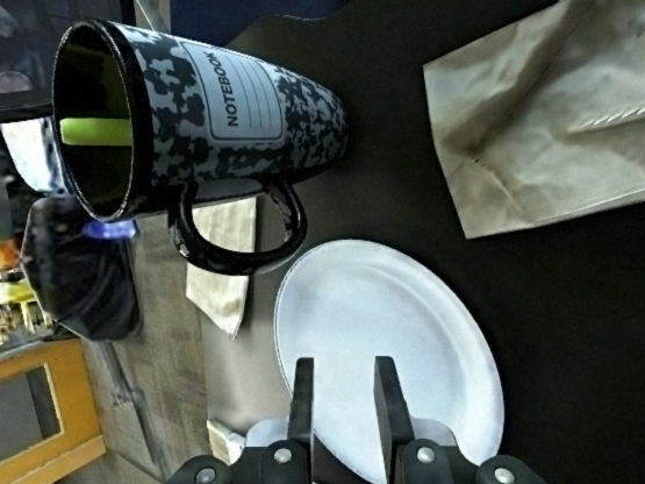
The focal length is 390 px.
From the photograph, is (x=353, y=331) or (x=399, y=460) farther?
(x=353, y=331)

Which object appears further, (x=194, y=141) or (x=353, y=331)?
(x=353, y=331)

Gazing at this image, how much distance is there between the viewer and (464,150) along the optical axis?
21.6 centimetres

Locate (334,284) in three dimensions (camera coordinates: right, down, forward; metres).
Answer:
(0.009, 0.033, 0.304)

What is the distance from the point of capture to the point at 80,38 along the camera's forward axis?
17.2cm

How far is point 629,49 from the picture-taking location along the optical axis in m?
0.163

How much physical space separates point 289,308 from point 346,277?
0.069 metres

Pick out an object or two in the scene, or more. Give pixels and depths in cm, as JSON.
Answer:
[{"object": "yellow green highlighter", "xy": [73, 134], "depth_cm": 19.1}]

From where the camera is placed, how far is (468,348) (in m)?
0.236

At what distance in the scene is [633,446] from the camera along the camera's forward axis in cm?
19.9

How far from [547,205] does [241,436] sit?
39.4 cm

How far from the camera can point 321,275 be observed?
1.005ft

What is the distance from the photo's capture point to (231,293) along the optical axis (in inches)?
15.69

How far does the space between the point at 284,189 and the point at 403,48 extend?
0.377ft

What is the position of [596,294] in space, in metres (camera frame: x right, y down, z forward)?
(0.138, 0.027, 0.196)

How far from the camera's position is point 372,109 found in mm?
256

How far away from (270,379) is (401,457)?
11.85 inches

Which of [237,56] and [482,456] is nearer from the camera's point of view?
[237,56]
